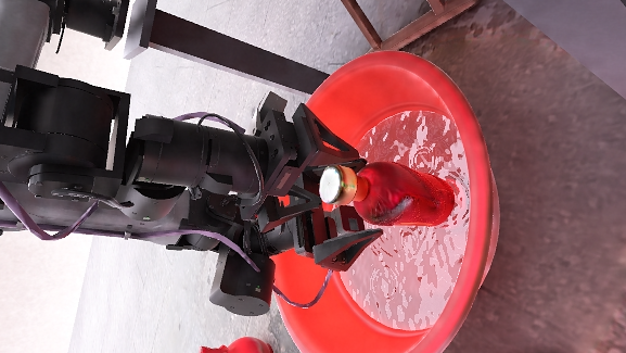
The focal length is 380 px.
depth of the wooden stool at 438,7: 628 millimeters
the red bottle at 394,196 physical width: 76 millimeters
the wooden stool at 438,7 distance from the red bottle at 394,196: 368 millimeters
